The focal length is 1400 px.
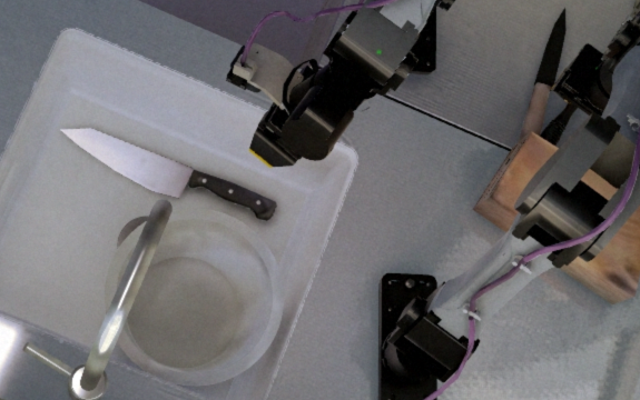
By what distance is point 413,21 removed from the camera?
1.433 meters

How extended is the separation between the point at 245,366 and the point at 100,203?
32.0 centimetres

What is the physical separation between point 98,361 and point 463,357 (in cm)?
42.3

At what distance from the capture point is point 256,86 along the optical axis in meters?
1.567

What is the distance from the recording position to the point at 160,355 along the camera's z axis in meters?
1.827

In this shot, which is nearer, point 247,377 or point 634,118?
point 634,118

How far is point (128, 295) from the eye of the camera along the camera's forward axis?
1.360m

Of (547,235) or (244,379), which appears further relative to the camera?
(244,379)

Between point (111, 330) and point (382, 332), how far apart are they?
436mm

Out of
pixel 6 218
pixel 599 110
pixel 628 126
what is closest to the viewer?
pixel 628 126

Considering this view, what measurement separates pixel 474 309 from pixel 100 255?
569 mm

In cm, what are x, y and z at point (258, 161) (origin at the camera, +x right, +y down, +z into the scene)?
(-8.3, -5.2, 190.2)

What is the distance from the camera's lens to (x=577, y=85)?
66.89 inches

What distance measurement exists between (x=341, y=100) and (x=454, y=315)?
0.891 ft

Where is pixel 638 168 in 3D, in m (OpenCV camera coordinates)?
(0.305, -0.030, 1.344)

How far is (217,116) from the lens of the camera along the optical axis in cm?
182.3

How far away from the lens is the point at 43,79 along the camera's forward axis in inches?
68.00

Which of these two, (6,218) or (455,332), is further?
(6,218)

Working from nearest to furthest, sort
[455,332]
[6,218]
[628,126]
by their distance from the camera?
[628,126], [455,332], [6,218]

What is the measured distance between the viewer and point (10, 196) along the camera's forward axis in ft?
5.957

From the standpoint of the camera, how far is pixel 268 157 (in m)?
1.616

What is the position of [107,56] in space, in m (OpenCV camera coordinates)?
(-0.268, -0.181, 1.768)

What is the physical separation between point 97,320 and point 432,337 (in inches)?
19.25
